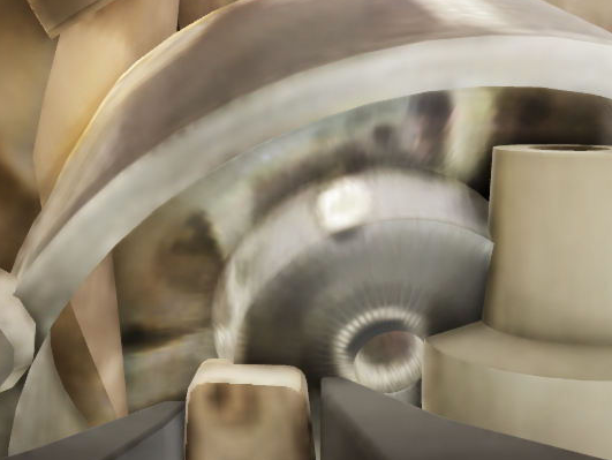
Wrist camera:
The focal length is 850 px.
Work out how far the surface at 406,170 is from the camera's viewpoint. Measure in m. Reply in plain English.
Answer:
Close to 0.095 meters.
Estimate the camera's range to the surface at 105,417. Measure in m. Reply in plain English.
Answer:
I'd estimate 0.100 meters.
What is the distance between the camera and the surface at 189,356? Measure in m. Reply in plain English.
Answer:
The camera is 0.103 meters from the surface at 189,356.
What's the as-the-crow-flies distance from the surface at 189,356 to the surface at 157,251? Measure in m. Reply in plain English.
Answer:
About 0.015 meters, straight-line.
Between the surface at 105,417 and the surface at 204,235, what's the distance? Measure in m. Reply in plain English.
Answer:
Roughly 0.025 meters.
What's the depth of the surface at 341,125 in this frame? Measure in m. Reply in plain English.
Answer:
Estimated at 0.092 meters.
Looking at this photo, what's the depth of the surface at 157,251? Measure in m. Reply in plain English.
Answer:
0.095 meters.
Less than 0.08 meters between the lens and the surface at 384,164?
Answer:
no
